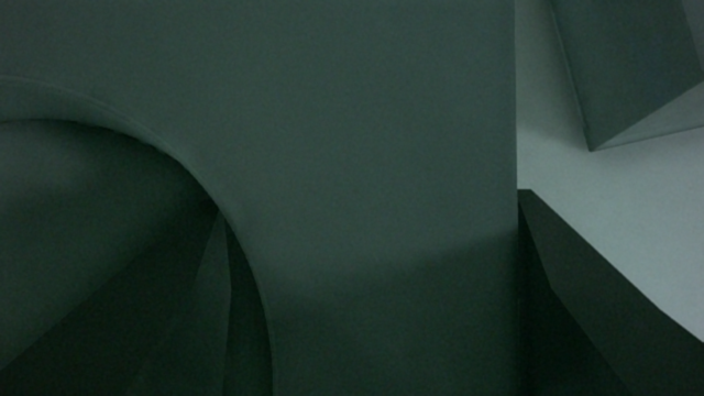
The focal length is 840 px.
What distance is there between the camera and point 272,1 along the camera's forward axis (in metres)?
0.07

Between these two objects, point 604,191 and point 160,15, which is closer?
point 160,15

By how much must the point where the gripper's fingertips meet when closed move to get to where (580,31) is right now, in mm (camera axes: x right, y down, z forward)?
(61, -52, 153)

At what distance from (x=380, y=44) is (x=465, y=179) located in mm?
13

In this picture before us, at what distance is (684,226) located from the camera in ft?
0.79

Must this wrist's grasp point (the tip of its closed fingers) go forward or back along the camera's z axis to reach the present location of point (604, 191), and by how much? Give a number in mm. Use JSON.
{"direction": "forward", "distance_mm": 167}

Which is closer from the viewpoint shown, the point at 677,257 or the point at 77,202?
the point at 77,202

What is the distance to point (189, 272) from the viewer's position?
0.06 meters

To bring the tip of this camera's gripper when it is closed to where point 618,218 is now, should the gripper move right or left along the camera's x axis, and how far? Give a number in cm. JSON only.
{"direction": "right", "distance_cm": 7.6}

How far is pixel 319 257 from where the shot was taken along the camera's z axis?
0.221 ft

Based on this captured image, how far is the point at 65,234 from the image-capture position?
83 mm

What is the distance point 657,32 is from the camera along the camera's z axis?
181mm

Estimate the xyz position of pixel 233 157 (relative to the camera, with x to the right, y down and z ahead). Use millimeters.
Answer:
(-10, -3, 69)

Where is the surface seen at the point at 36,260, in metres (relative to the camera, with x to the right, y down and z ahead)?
(-0.031, 0.006, 0.083)

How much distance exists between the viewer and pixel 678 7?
0.554ft

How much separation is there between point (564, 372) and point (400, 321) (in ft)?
0.05

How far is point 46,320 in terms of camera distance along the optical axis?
0.268ft

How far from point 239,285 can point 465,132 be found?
1.11 inches

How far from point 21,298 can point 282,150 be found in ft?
0.11

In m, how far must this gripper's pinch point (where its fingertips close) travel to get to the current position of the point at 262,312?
0.01

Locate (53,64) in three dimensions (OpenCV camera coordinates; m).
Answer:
(-0.025, -0.011, 0.070)

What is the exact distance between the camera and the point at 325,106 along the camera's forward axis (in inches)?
2.72

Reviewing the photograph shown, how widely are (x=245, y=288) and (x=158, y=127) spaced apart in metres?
0.02

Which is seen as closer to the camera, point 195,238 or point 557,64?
point 195,238

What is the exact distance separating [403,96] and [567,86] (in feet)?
0.62
